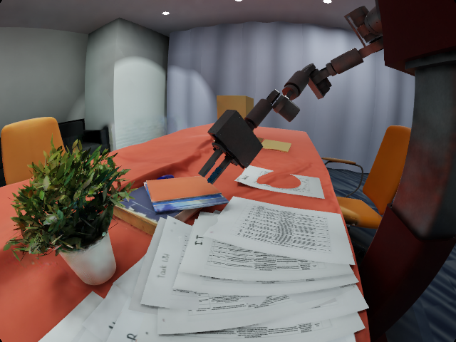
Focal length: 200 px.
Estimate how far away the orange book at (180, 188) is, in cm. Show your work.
Real size ~ 19.1 cm
Edges: (148, 191), (214, 186)
Apparent size = sqrt((214 - 148)**2 + (191 - 186)**2) = 66 px
Distance from the camera = focal length * real size / apparent size = 200 * 19.1 / 66 = 57.9 cm
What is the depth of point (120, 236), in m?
0.379
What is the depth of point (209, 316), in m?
0.222
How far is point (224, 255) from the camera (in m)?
0.352
